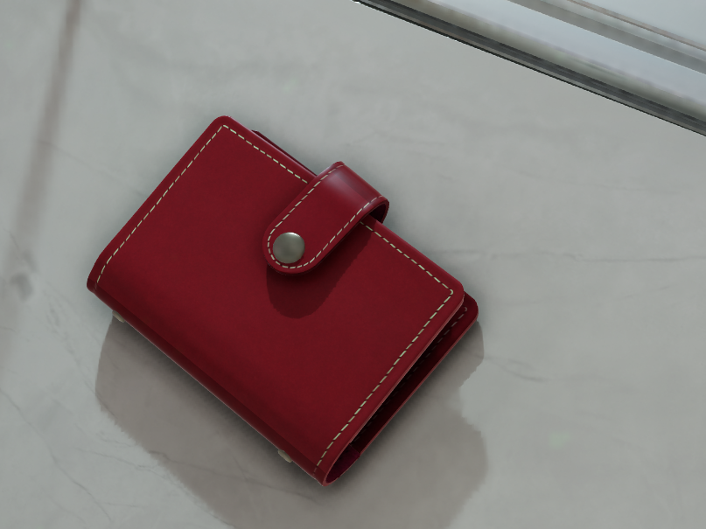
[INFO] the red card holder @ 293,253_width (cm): 11
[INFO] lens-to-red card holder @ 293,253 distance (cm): 36
